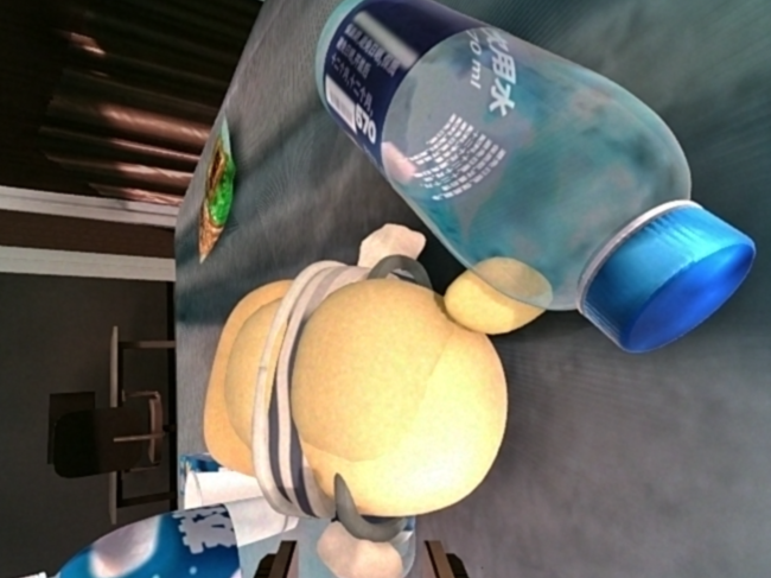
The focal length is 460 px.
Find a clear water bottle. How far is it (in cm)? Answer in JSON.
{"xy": [542, 145], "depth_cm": 11.4}
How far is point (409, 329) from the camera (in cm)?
16.2
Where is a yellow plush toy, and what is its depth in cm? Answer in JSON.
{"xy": [403, 432], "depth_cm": 15.7}
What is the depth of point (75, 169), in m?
1.067
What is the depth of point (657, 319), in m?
0.110
